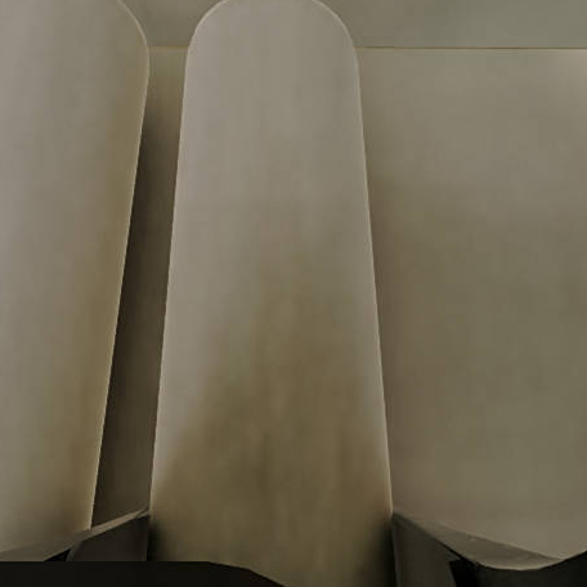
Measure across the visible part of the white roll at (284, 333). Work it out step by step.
Physical span ≈ 5.6 cm
Edge pixels: (163, 343), (378, 327)
Span in the image = √((378 - 163)² + (343 - 327)²) = 216 px
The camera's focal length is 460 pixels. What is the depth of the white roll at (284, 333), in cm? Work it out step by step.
Distance = focal length · physical span / span in the image = 460 · 5.6 / 216 = 11.9 cm
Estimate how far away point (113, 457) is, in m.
0.16
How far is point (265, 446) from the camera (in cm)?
9.6
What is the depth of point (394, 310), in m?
0.18
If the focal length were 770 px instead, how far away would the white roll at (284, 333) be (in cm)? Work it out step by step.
Distance = focal length · physical span / span in the image = 770 · 5.6 / 216 = 20.0 cm
